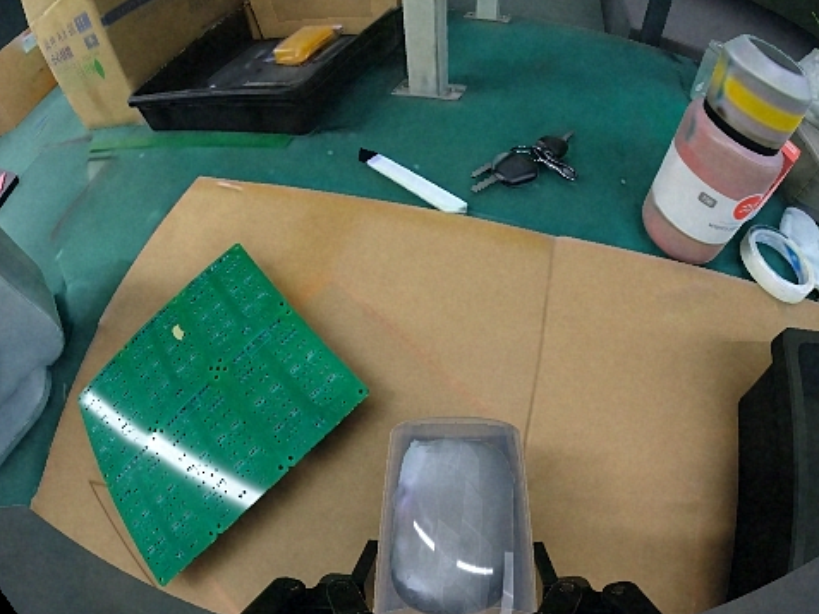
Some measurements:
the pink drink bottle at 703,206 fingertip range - 29 centimeters
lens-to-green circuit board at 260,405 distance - 21 centimeters
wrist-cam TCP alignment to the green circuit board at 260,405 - 12 centimeters to the left; 6 centimeters up
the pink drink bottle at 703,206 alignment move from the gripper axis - 19 centimeters to the right; 20 centimeters up
